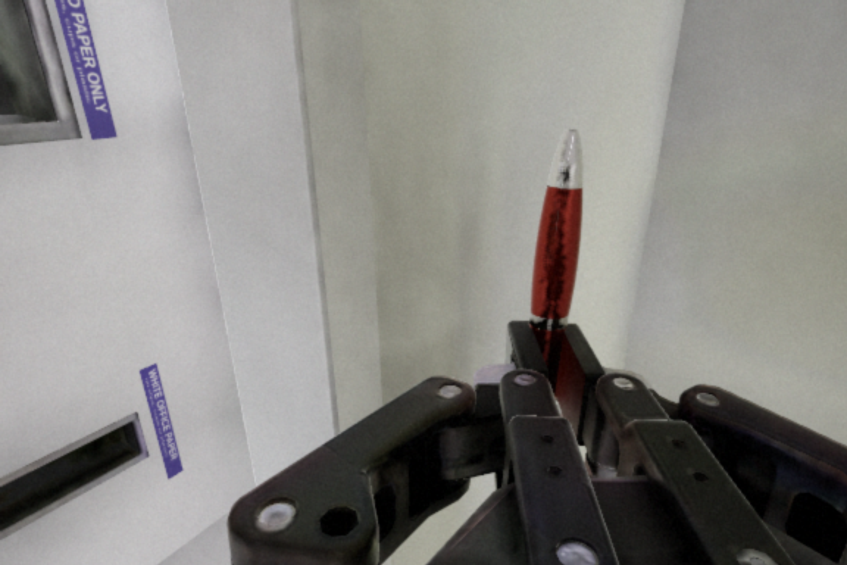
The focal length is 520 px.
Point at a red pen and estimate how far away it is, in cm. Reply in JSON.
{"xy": [553, 255], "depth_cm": 14.9}
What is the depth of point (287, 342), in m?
0.164
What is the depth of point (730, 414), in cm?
11.6
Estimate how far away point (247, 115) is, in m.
0.138
